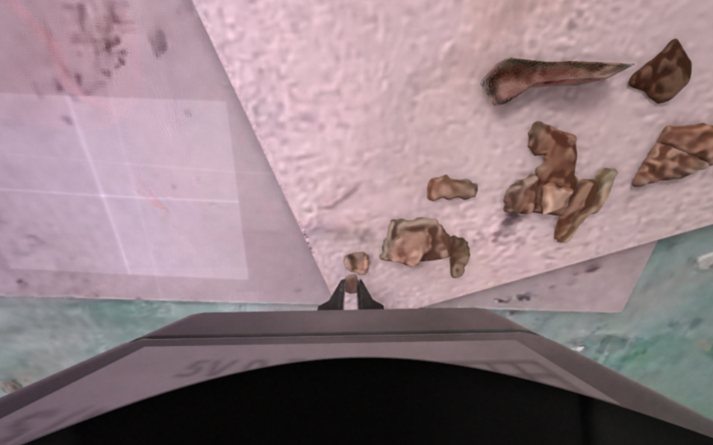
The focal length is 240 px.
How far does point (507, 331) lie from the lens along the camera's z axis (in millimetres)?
20

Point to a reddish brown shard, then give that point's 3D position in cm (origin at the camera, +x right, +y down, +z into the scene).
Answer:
(534, 74), at (9.3, -7.7, 12.5)

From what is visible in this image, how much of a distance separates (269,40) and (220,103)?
0.047 meters

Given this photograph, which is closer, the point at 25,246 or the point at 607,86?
the point at 607,86

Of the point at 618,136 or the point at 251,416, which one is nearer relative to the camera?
the point at 251,416

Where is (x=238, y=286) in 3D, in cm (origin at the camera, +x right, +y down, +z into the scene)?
(-9.6, 5.2, 19.1)

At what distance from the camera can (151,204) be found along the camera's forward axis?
0.167 metres

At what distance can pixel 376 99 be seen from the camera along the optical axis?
0.451 ft

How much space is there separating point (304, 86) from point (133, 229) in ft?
0.539

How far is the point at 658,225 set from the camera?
6.55 inches

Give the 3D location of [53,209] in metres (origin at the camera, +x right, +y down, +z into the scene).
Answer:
(-0.219, -0.010, 0.168)

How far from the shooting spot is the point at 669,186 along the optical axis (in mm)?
157

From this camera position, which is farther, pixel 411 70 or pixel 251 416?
pixel 411 70

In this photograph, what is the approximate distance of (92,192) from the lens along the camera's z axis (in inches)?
6.44

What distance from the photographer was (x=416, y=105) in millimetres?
139

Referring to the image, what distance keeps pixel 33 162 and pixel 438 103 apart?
0.878 feet

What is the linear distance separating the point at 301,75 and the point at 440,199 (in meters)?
0.113

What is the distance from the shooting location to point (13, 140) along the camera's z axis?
15.1 centimetres
